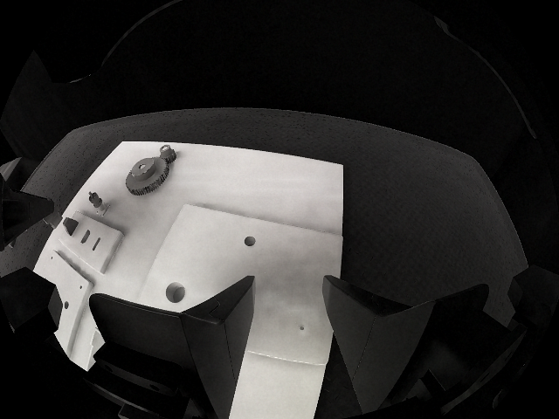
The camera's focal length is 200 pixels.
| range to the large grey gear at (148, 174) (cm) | 20.4 |
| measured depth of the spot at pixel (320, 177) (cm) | 22.7 |
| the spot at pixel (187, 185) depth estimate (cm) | 21.5 |
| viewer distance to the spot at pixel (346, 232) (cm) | 19.2 |
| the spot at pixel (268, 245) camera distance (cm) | 15.8 |
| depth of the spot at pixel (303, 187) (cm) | 21.6 |
